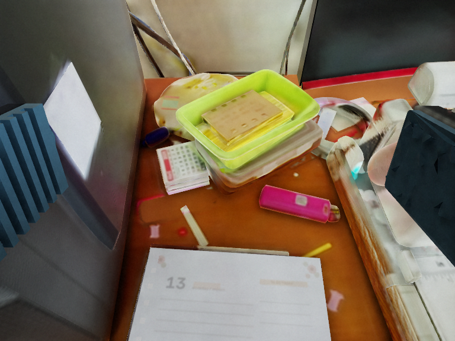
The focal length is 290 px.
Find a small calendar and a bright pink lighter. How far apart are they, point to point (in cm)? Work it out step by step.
Small calendar: pixel (184, 164), depth ≈ 30.6 cm
Bright pink lighter: pixel (288, 205), depth ≈ 28.7 cm
Difference in the image plane ≈ 11.4 cm
Depth difference = 30.6 - 28.7 = 1.9 cm
Straight-line distance = sqrt(difference in the image plane^2 + depth difference^2) = sqrt(11.4^2 + 1.9^2) = 11.6 cm
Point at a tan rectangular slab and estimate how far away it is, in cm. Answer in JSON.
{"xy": [259, 114], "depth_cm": 28.9}
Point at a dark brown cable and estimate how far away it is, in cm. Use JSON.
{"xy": [142, 44], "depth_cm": 41.7}
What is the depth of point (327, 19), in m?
0.256
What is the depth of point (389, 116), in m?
0.248
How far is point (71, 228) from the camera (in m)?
0.177
